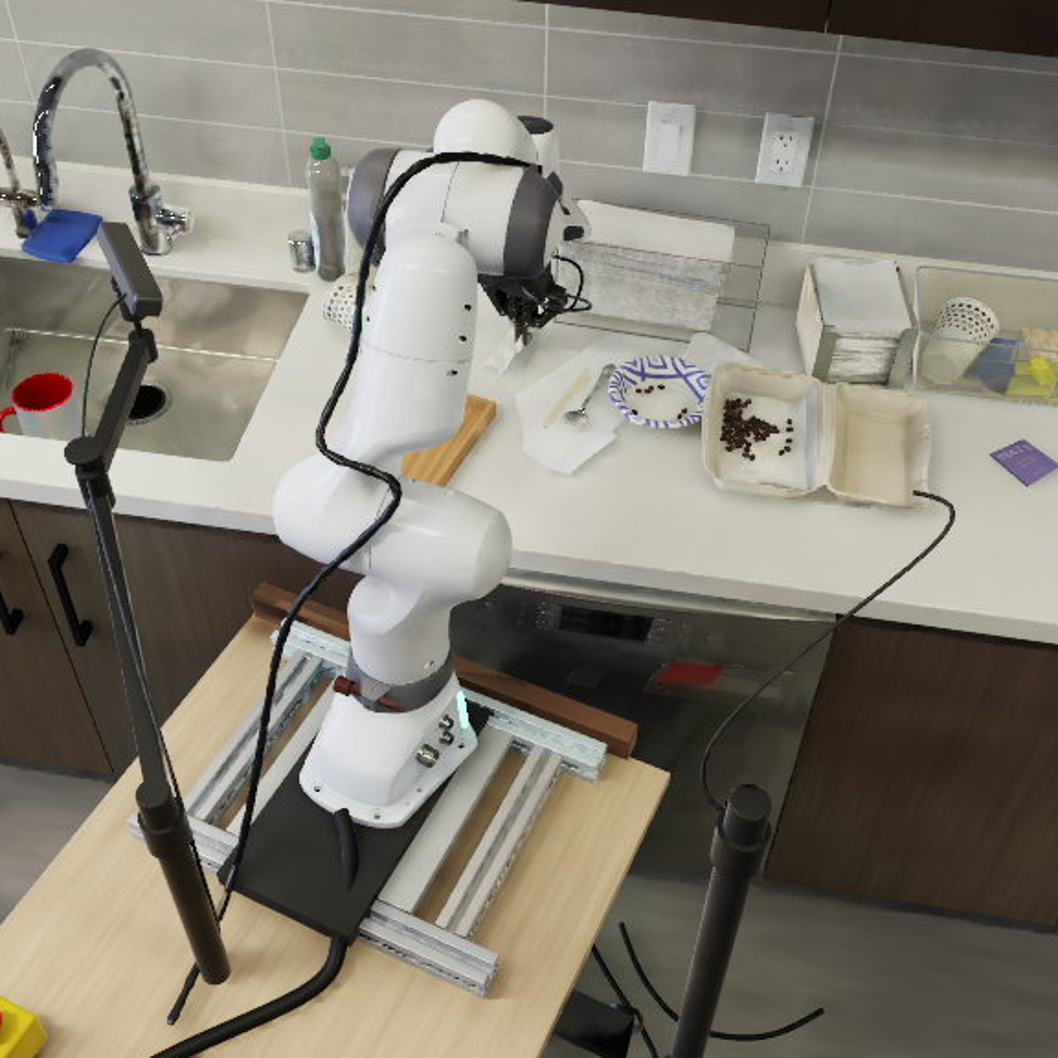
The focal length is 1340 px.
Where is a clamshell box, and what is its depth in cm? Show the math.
Position in the image: (867, 427)
Edges: (702, 423), (931, 453)
Apparent size = √((931 - 702)² + (453 - 423)²) = 231 px
True size ≈ 31.9 cm
Depth = focal length × true size / apparent size = 1340 × 31.9 / 231 = 185.0 cm
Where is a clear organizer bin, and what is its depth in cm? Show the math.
Position in the image: (1005, 370)
Edges: (1029, 403), (1042, 277)
Apparent size = √((1042 - 1029)² + (403 - 277)²) = 127 px
True size ≈ 19.6 cm
Depth = focal length × true size / apparent size = 1340 × 19.6 / 127 = 206.8 cm
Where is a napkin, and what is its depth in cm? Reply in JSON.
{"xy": [515, 362], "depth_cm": 201.0}
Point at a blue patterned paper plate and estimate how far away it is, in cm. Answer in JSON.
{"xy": [656, 412], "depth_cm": 193.9}
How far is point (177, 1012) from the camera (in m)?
1.396
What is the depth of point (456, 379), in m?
1.298
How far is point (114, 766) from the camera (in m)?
2.389
